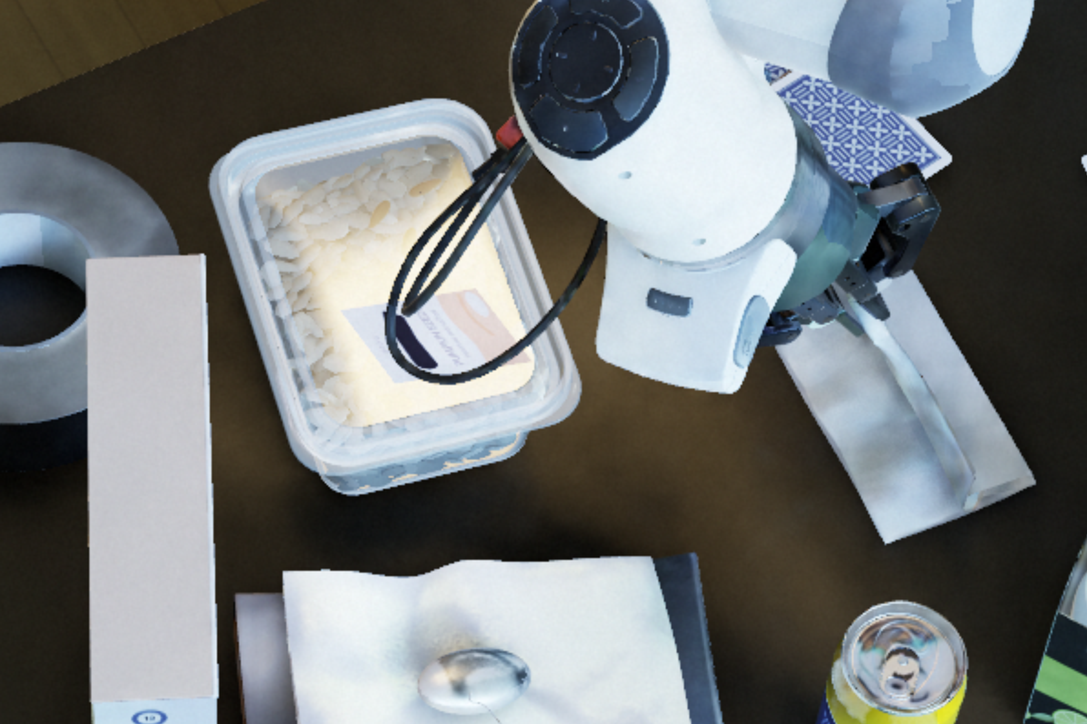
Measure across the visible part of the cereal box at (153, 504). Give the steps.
Real size ≈ 4.7 cm
Endpoints: (89, 506), (211, 503)
Size in the image = √((211 − 89)² + (506 − 503)²) = 122 px
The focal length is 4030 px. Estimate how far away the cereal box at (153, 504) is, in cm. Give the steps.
Depth = focal length × real size ÷ size in the image = 4030 × 4.7 ÷ 122 = 155.3 cm
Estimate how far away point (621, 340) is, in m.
1.71
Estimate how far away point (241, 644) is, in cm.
179.2
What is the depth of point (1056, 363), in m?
1.95
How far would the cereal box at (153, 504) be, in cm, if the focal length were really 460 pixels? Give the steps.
Depth = focal length × real size ÷ size in the image = 460 × 4.7 ÷ 122 = 17.7 cm
